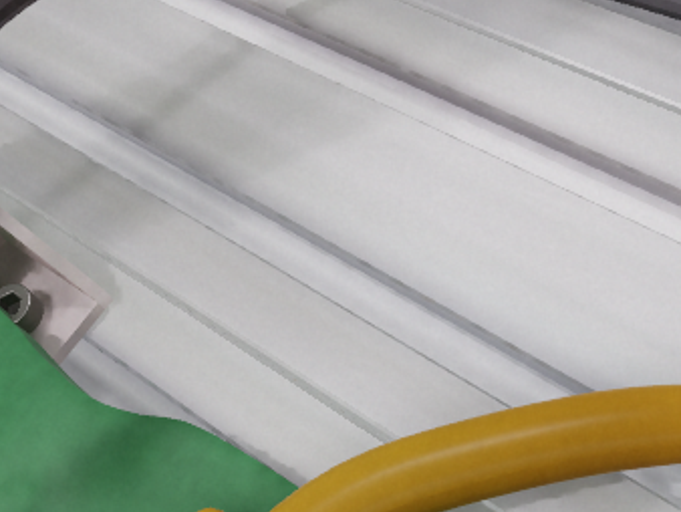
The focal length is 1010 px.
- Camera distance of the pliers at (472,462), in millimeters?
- 166 millimeters
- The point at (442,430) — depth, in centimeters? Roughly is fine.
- 17 centimeters
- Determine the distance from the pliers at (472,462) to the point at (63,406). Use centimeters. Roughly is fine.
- 8 centimeters
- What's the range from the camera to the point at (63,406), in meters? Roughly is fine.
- 0.19 meters
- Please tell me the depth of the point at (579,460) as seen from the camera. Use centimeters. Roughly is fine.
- 16 centimeters
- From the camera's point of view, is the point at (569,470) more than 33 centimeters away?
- no
